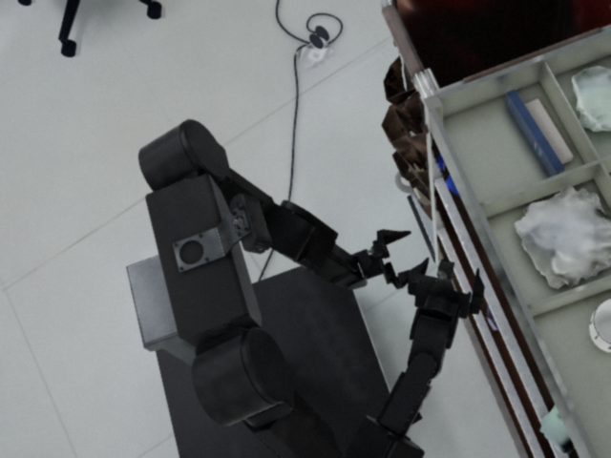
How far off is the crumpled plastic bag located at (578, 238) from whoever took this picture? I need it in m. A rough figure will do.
1.2 metres
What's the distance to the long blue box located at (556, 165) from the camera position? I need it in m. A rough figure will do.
1.3 metres
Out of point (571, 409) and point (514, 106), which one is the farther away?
point (514, 106)
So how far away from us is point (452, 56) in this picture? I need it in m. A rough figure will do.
1.8 metres
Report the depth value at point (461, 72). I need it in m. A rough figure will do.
1.8 metres
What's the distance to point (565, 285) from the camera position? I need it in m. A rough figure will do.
1.2 metres
